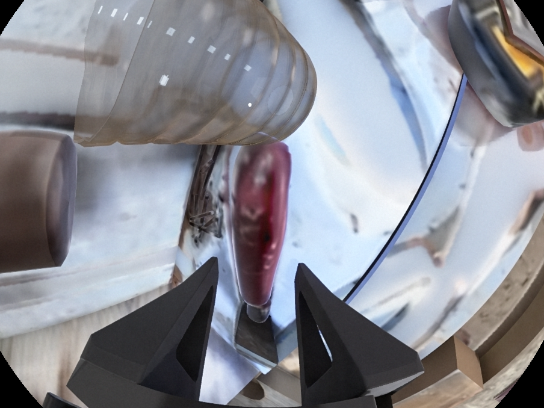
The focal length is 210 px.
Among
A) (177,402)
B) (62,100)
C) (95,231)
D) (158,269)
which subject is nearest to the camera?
(177,402)

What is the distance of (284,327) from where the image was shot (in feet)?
0.451

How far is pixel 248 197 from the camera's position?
102mm

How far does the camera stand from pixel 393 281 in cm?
10.1

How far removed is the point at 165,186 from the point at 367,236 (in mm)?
136

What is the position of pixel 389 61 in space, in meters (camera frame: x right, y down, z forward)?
(0.058, -0.069, 0.078)

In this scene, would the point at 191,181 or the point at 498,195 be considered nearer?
the point at 498,195

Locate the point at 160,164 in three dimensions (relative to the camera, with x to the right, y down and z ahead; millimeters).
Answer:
(-75, -26, 131)

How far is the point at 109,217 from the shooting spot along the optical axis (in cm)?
11.6

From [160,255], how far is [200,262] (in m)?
0.042

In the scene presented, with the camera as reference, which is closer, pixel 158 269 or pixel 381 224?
pixel 381 224

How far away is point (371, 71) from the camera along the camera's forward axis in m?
0.084

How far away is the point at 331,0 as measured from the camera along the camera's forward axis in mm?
82

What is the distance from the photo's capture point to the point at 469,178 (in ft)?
0.237

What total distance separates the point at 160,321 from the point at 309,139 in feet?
0.339

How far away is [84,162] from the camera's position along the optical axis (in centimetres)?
8.5

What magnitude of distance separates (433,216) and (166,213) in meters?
0.181
